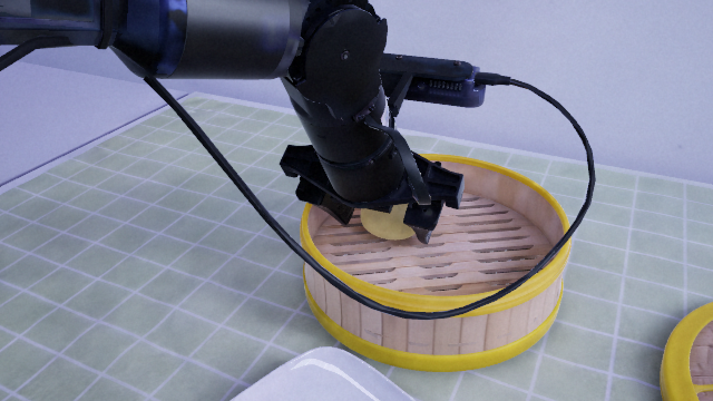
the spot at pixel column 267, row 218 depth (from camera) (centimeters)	25
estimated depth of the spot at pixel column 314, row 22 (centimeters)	26
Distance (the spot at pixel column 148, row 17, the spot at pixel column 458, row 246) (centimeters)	33
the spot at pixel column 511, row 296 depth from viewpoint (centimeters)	37
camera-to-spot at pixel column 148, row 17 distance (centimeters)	21
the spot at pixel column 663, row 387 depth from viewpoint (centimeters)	37
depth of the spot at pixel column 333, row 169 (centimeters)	37
